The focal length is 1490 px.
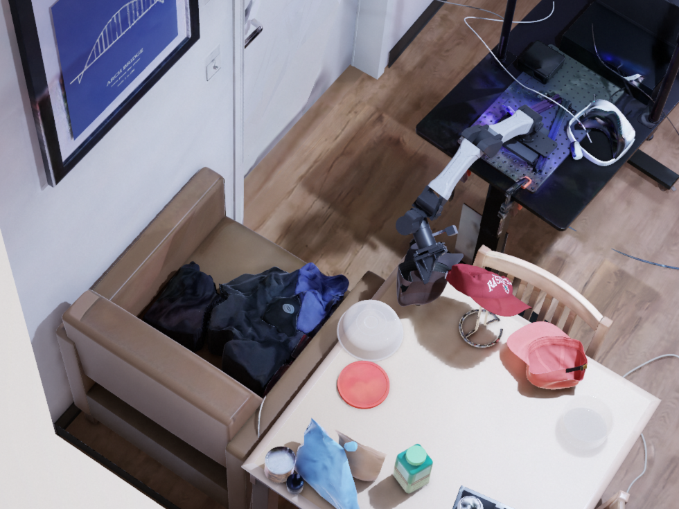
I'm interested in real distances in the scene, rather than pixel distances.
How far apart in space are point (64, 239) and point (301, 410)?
86.2 centimetres

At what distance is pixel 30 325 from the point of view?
14.747ft

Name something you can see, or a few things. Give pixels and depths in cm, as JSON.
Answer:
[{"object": "clear bowl", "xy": [581, 417], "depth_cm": 442.7}, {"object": "blue bag", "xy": [312, 466], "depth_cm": 424.9}, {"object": "red cap", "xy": [495, 300], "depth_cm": 428.6}, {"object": "red-orange lid", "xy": [355, 391], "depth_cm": 443.8}, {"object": "coral-pink cap", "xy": [548, 368], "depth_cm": 450.5}, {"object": "headset", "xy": [606, 116], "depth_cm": 475.9}]

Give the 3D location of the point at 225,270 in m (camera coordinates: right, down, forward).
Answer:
(-0.386, 0.054, 5.032)

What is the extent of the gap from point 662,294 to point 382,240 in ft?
3.497

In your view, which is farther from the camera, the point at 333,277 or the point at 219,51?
the point at 333,277

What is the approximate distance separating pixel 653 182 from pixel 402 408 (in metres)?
1.898

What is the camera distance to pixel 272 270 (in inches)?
193.83

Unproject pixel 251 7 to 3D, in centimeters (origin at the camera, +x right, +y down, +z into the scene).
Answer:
(-28.9, -81.4, 490.7)

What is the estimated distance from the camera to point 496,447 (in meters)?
4.373

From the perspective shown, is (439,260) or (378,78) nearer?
(439,260)

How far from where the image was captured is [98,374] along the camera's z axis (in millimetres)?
4707

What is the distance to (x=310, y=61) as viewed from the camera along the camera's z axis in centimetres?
564.9

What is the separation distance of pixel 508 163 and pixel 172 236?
110.8cm

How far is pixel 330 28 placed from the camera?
5631 mm

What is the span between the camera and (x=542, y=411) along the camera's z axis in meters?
4.438

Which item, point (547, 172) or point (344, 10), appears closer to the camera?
point (547, 172)

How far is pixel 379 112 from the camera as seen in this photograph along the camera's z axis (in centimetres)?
594.4
